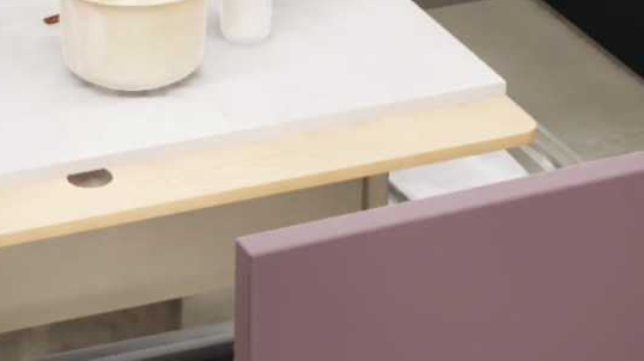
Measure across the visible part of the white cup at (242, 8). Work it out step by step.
Actual span ≈ 6.4 cm
Opposite edges: (220, 8), (271, 8)
Span in the image = 271 − 220 = 51 px
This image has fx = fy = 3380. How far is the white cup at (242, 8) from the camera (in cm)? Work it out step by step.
Distance = focal length × actual span ÷ span in the image = 3380 × 6.4 ÷ 51 = 424.2 cm
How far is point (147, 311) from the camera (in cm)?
455.4
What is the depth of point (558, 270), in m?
2.59
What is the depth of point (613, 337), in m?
2.64
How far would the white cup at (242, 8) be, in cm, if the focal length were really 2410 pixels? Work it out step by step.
Distance = focal length × actual span ÷ span in the image = 2410 × 6.4 ÷ 51 = 302.4 cm
